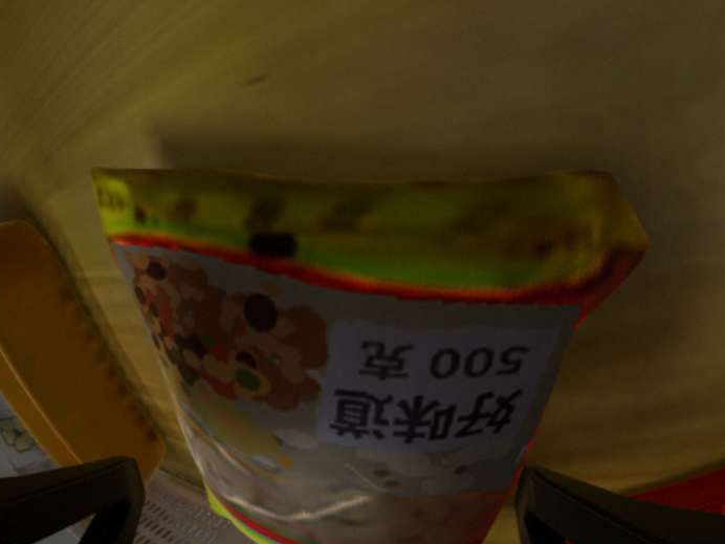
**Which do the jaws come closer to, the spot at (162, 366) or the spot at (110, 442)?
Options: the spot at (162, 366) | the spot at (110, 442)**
the spot at (162, 366)

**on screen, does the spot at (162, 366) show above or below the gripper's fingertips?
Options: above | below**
above

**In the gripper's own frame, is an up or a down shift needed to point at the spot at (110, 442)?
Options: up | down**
down

